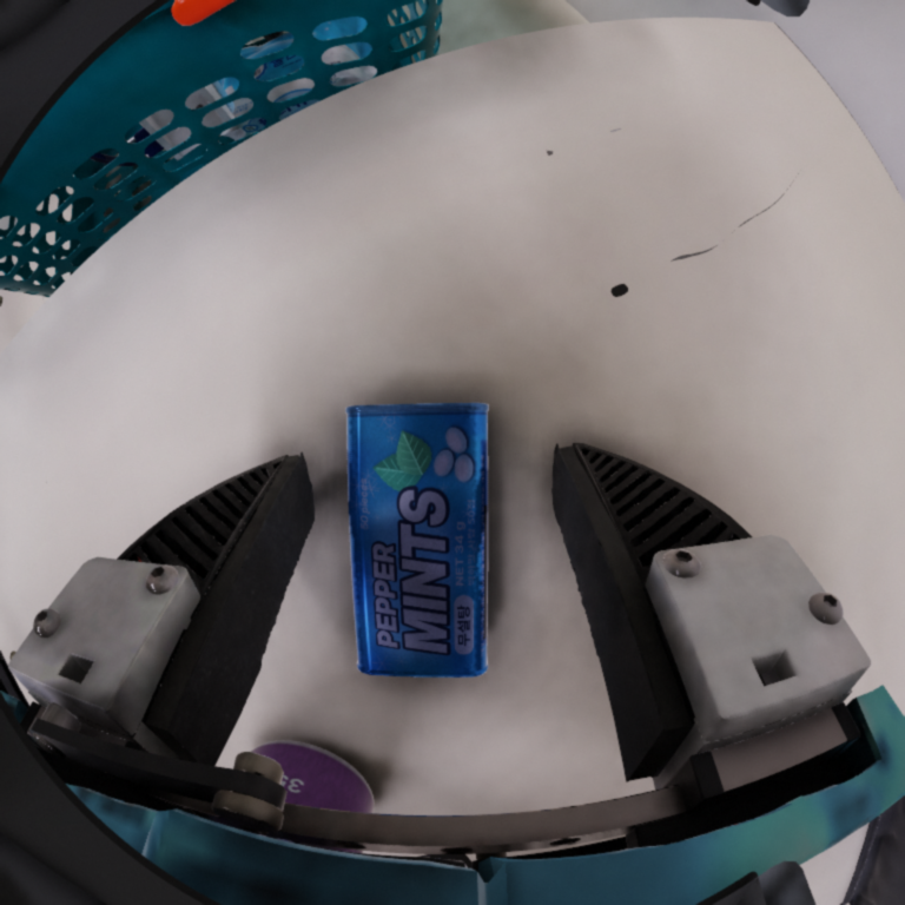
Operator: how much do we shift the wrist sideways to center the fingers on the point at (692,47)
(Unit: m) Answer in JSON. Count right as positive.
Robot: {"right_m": 0.124}
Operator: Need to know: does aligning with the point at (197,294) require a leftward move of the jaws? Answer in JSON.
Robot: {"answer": true}
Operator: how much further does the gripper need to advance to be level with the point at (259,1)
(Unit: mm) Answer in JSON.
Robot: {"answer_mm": 42}
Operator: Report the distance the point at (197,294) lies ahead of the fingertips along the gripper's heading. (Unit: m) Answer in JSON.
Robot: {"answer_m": 0.037}
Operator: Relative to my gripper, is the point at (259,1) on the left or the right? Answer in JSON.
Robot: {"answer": "left"}
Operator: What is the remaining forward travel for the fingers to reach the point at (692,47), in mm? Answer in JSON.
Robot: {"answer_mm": 93}
